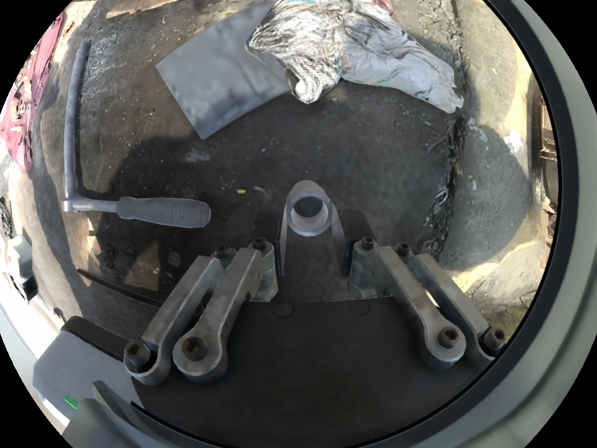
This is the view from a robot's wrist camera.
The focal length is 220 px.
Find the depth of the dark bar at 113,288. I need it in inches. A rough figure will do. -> 11 inches
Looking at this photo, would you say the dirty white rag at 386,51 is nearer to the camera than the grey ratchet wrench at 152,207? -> yes
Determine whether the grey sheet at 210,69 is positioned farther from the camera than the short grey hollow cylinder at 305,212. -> yes
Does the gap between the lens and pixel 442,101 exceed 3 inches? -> yes
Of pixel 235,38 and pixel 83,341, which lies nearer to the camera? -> pixel 235,38
